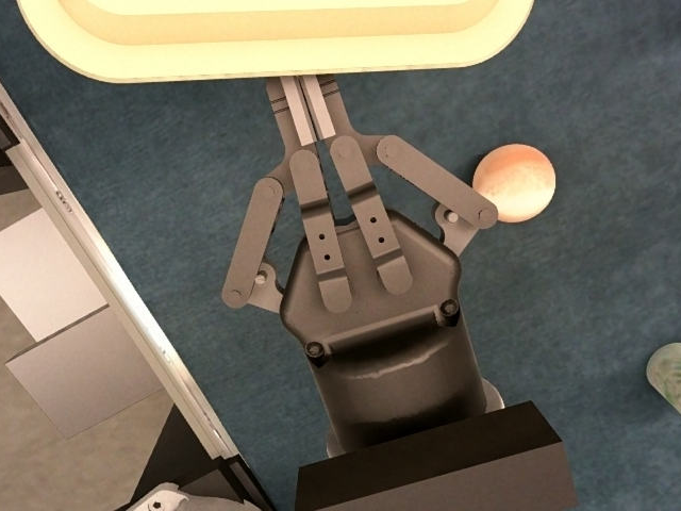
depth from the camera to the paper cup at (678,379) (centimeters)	45
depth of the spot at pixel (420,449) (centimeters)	17
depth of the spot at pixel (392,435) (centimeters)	20
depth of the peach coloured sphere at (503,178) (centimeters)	38
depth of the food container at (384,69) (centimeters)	19
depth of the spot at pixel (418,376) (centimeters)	19
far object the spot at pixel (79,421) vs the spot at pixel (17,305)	spot at pixel (17,305)
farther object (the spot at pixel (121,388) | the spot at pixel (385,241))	spot at pixel (121,388)
